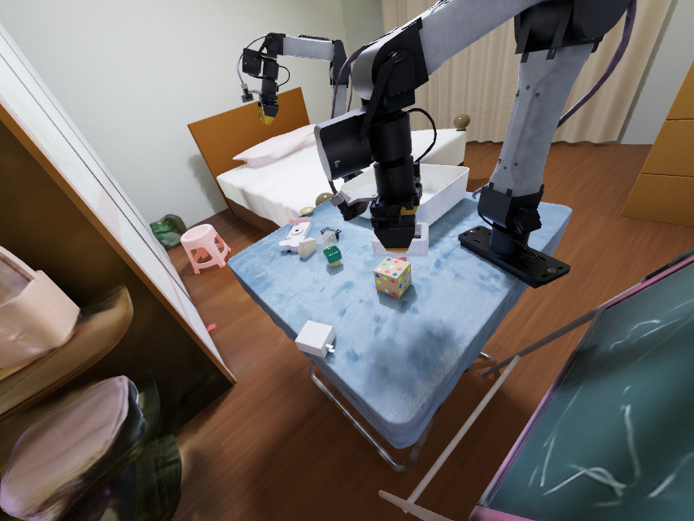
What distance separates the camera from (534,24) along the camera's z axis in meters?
0.37

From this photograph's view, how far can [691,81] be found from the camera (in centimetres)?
128.6

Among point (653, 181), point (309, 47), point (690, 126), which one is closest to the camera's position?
point (309, 47)

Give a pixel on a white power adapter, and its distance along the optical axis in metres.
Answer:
[313,333], 0.477 metres

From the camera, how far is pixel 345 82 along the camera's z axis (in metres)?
0.97

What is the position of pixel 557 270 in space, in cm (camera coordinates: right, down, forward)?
(37.1, 1.7, 50.8)

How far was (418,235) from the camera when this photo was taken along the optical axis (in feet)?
1.44

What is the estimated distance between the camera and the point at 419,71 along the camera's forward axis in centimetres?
30.3

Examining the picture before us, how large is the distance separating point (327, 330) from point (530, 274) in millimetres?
386

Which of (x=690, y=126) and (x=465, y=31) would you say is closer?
(x=465, y=31)

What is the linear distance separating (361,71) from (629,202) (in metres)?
2.04

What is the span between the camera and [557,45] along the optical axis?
13.76 inches

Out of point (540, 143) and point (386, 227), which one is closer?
point (386, 227)

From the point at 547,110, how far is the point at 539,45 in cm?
8.7

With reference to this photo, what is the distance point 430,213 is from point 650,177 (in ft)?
5.26

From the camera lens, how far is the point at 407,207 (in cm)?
37.6

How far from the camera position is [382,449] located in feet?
2.99

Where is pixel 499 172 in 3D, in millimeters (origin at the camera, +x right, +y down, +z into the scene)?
(255, -152, 472)

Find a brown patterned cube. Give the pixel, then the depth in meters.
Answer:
(386, 277), 0.531 meters
